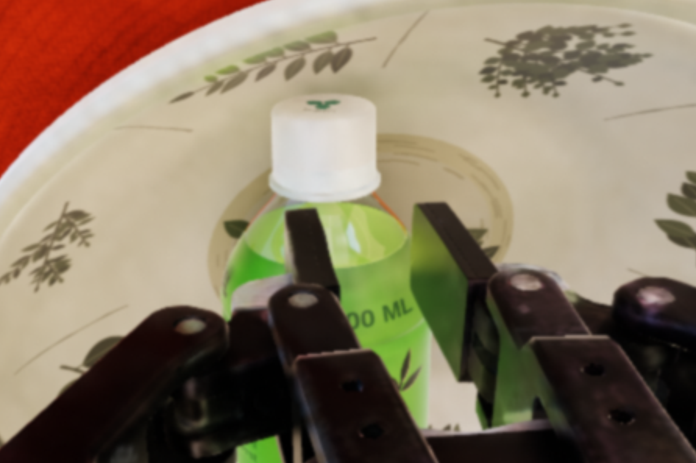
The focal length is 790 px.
How big is the sideways gap from the hand to point (81, 247), and which way? A rough figure will do.
Left: 8 cm
Report the distance the white bottle cap lies ahead of the fingertips along the gripper's heading. A rough figure will do.
5 cm
